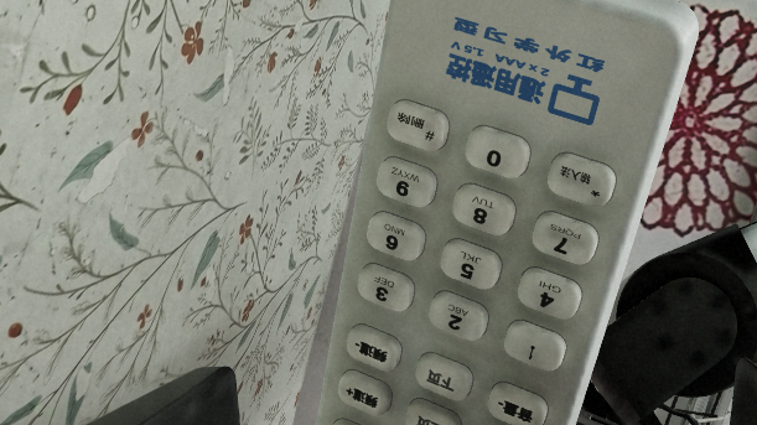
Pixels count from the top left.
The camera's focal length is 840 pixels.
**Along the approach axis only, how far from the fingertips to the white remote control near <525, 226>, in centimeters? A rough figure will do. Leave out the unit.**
2

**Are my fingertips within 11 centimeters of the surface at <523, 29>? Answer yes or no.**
Yes.

